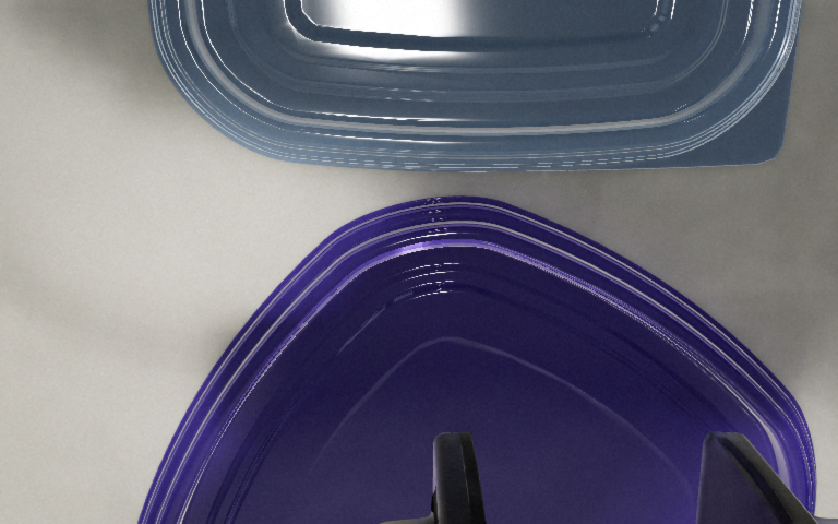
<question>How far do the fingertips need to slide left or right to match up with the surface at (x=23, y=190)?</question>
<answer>0.124 meters to the left</answer>
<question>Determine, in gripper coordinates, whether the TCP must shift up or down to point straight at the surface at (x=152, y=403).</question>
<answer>down</answer>
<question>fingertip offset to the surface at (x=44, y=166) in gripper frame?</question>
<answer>0.119 meters to the left; 0.043 meters up; 0.085 meters forward</answer>
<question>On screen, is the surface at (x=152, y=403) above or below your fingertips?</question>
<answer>above</answer>
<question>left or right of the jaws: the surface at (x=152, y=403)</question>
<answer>left</answer>
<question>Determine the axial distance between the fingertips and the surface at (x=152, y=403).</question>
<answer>~0.086 meters</answer>
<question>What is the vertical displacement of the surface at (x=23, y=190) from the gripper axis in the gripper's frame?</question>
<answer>0.037 meters up</answer>
